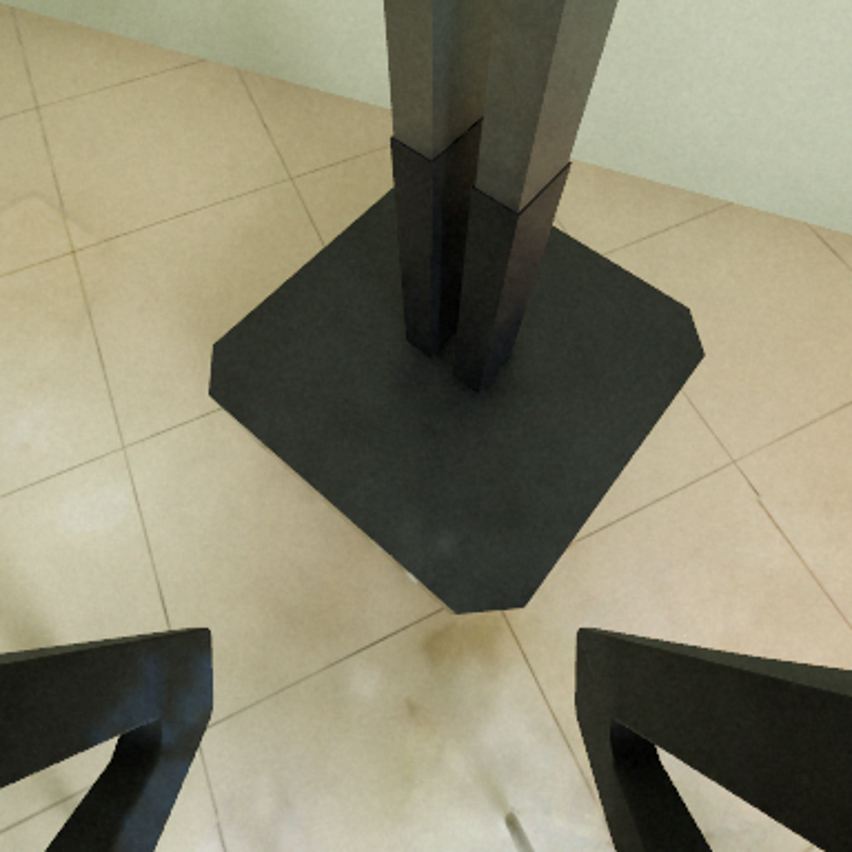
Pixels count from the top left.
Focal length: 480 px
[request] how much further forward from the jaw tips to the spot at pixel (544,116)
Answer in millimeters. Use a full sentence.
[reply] The remaining forward travel before the fingers are even with the spot at pixel (544,116) is 271 millimeters.
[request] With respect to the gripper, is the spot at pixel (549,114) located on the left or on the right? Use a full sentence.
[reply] With the gripper as reference, the spot at pixel (549,114) sits to the right.
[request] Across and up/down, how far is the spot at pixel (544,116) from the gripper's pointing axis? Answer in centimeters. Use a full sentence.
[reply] The alignment correction needed for the spot at pixel (544,116) in gripper coordinates is 8.6 centimeters to the right and 23.7 centimeters up.
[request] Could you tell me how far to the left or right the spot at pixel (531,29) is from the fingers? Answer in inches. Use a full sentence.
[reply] The lateral move that lines the hand up with the spot at pixel (531,29) is 2.6 inches to the right.
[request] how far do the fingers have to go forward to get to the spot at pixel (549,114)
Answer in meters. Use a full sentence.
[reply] Measured along the approach axis, the fingertips are short of the spot at pixel (549,114) by 0.274 meters.
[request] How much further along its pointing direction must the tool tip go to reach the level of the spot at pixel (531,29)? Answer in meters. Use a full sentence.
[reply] Along the tool axis, the spot at pixel (531,29) sits beyond the tool tip by 0.228 meters.
